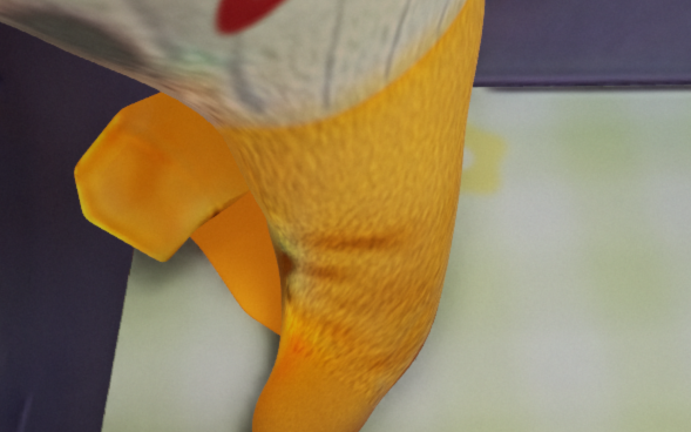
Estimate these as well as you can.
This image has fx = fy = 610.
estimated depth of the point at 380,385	14.5 centimeters.
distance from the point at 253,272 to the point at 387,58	8.4 centimeters.
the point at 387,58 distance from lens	11.1 centimeters.
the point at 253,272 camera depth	17.4 centimeters.
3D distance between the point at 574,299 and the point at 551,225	2.4 centimeters.
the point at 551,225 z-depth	18.2 centimeters.
